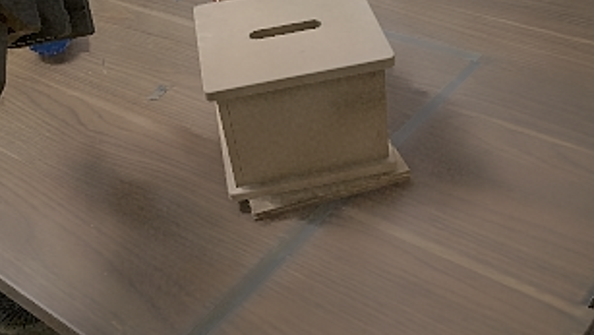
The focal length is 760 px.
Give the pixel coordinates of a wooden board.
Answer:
(266, 212)

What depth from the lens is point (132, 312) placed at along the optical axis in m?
0.580

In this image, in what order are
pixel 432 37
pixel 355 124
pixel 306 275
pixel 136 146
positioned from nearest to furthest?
pixel 306 275 < pixel 355 124 < pixel 136 146 < pixel 432 37

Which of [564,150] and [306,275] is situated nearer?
[306,275]

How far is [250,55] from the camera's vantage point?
61.8cm

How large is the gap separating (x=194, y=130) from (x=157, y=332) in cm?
25.7

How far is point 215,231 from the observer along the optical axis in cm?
64.1

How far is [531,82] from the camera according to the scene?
2.486ft

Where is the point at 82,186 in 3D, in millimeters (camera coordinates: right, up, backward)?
(-200, -18, -713)

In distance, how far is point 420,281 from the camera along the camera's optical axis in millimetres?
568

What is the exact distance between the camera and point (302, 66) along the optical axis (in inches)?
23.38

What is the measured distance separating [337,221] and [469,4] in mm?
390

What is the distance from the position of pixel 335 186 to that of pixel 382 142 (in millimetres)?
54

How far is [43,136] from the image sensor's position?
0.789 meters

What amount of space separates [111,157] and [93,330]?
220mm

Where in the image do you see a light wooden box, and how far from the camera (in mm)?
(314, 55), 605 mm

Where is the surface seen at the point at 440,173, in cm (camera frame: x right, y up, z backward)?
(12.5, -0.5, -66.5)

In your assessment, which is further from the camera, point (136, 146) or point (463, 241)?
point (136, 146)

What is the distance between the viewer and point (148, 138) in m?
0.763
